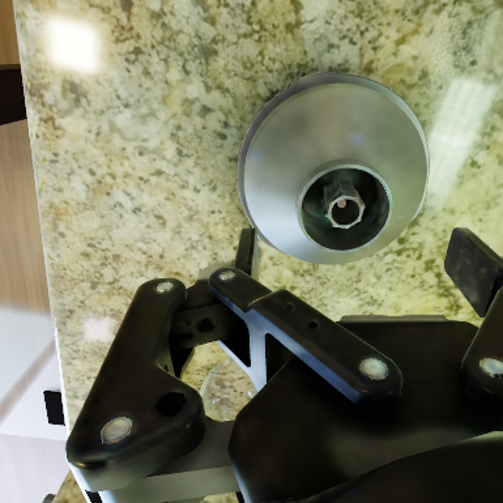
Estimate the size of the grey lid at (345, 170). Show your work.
Real size: about 13.0 cm
Edge pixels: (237, 157), (428, 180)
Size in the image = sqrt((428 - 237)^2 + (180 - 157)^2) = 192 px
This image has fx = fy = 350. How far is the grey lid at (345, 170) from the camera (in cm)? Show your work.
Distance from the camera = focal length * real size / size in the image = 350 * 13.0 / 192 = 23.7 cm
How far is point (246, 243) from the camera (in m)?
0.136
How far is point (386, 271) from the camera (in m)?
0.323
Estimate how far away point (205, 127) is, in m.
0.259
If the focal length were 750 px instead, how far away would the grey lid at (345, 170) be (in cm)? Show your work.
Distance from the camera = focal length * real size / size in the image = 750 * 13.0 / 192 = 50.8 cm
